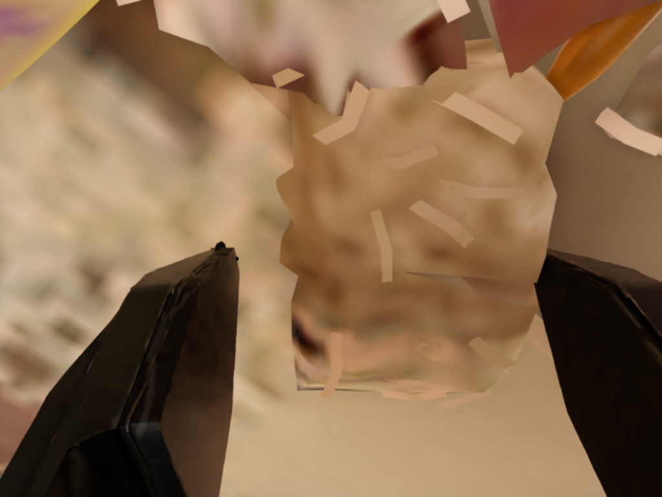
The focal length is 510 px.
Who's closer to the camera, the spot at pixel x=302, y=323 or the spot at pixel x=487, y=165?
Answer: spot at pixel x=487, y=165
how much deeper in the frame is the spot at pixel x=623, y=96 than the spot at pixel x=64, y=470
(in centimetres) Leave out the unit.
Answer: 3.8
Which has the lower depth value, the spot at pixel x=470, y=358 or the spot at pixel x=320, y=2?
Answer: spot at pixel x=320, y=2
Distance of the spot at pixel x=410, y=154 from the lens in centimetres? Leave out the unit.
Answer: 8.5
How far is the spot at pixel x=320, y=2 to the spot at pixel x=487, y=165 in centimetres? Leave out the unit.
Answer: 3.8
